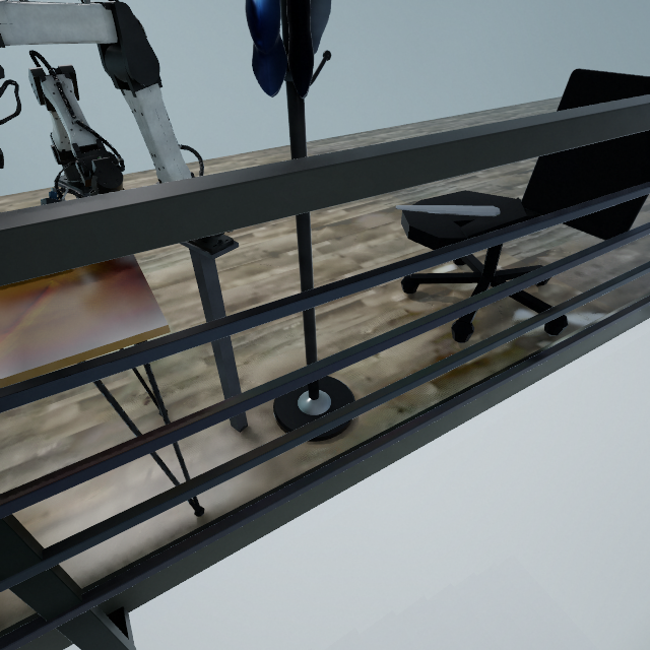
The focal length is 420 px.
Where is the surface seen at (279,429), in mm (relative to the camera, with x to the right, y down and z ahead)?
(-160, 369, 1498)

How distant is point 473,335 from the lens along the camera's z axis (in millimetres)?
1884

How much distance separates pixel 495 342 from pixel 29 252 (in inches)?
42.54

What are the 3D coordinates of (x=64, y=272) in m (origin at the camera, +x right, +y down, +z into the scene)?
(-0.578, -0.116, 0.938)

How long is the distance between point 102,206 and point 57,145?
3.098 feet

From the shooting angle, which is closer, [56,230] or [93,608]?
[56,230]

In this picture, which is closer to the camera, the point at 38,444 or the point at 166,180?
the point at 166,180

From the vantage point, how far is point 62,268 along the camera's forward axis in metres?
0.524

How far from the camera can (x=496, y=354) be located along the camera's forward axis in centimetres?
178.2

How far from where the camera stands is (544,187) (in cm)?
159.6

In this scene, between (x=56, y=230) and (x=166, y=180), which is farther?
(x=166, y=180)

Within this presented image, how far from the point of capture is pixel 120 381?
1700 mm

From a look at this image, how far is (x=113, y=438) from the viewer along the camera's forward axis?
4.858ft

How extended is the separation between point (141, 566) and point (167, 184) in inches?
31.78

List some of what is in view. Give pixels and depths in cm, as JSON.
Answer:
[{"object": "black coat stand", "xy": [272, 69], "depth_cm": 85.2}]

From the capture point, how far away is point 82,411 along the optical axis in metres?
1.578

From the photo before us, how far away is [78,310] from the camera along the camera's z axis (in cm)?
82.3

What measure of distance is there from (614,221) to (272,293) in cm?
147.1
